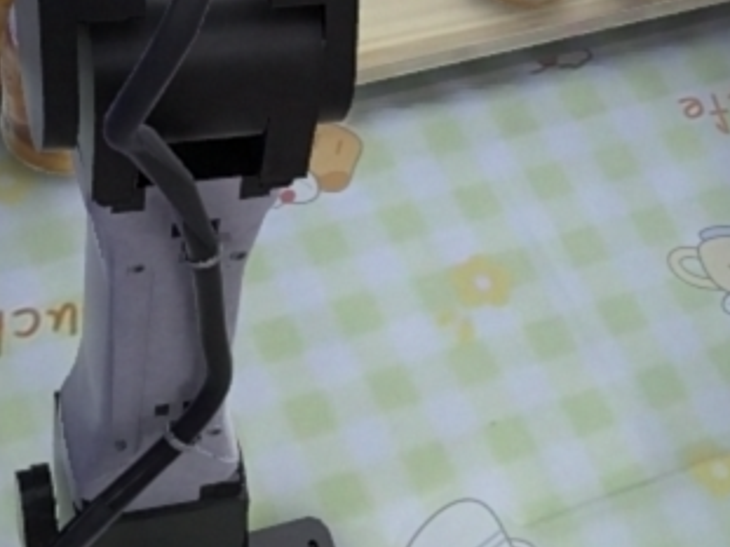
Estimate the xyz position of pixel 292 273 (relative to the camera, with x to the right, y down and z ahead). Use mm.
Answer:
(-38, 0, 954)

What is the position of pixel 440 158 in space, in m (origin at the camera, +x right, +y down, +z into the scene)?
(0.042, -0.064, 1.011)

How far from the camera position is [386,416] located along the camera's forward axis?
91.7 cm

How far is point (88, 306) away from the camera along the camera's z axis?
64.8 cm

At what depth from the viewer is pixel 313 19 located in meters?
0.518

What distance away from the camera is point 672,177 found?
102.9cm

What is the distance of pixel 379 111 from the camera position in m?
1.022

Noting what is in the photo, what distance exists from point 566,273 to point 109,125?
0.545 metres

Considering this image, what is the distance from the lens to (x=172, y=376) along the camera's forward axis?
0.635 metres

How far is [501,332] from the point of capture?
37.57 inches

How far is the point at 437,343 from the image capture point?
0.944 meters

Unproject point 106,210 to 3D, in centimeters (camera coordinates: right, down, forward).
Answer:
(-7.8, -1.9, 55.5)

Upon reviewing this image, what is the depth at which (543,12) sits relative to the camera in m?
1.024
